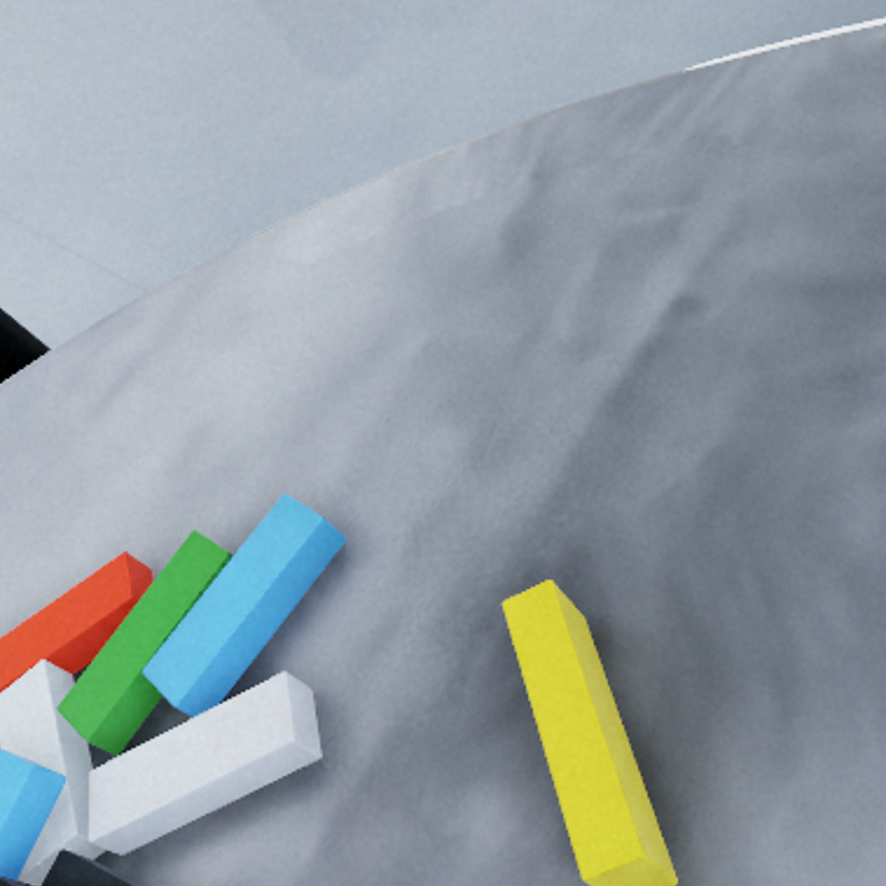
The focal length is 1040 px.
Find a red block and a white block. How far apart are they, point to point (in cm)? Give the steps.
Red block: pixel (87, 611), depth ≈ 25.3 cm
White block: pixel (167, 798), depth ≈ 20.8 cm
Offset in the image plane ≈ 4.3 cm
Depth offset = 25.3 − 20.8 = 4.5 cm
Total distance = √(offset in the image plane² + depth offset²) = √(4.3² + 4.5²) = 6.2 cm
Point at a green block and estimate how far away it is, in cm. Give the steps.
Pixel: (120, 711)
Edge pixels: (82, 738), (224, 549)
Apparent span = √((224 − 82)² + (738 − 549)²) = 236 px
Real span ≈ 5.1 cm
Distance = focal length × real span ÷ apparent span = 1040 × 5.1 ÷ 236 = 22.5 cm
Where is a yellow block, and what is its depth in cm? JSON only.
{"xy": [634, 868], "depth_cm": 15.3}
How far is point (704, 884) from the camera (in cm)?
16.0
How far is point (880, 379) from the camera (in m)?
0.194
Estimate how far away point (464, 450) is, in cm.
23.6
